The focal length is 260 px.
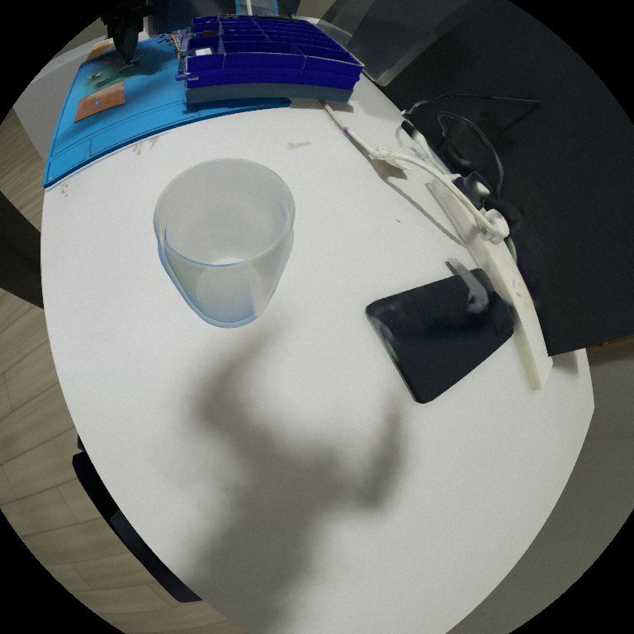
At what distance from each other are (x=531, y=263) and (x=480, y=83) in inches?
9.46

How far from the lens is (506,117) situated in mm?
175

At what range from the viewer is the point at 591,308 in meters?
0.165

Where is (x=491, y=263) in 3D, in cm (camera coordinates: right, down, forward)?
(19.0, -5.8, 22.8)

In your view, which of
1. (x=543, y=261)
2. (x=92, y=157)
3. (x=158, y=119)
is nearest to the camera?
(x=92, y=157)

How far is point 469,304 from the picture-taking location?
21.4cm

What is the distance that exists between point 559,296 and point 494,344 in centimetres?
11.7

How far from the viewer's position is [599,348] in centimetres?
53.4

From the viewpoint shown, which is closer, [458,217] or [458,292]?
[458,292]

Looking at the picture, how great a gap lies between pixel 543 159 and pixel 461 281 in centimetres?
18.7

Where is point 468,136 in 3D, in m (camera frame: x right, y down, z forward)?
(0.196, -0.234, 0.231)

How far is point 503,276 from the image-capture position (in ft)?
0.735

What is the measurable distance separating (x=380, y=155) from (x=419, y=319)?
16.4 centimetres

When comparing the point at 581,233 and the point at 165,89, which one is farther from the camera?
the point at 165,89

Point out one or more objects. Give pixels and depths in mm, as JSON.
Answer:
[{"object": "flat black slab", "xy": [420, 327], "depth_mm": 190}, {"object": "translucent container", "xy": [233, 212], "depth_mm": 122}, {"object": "grey translucent panel", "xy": [341, 32], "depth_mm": 229}]

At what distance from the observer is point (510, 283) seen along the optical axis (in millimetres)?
227

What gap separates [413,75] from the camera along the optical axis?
0.242 m

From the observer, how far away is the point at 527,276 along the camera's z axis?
0.769 feet
